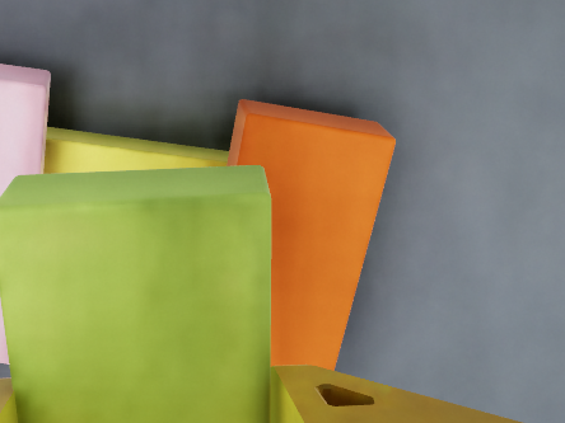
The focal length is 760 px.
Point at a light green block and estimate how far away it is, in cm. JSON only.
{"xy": [94, 388], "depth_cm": 8.9}
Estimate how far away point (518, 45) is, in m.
0.164
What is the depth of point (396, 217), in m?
0.178
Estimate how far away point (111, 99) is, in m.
0.168
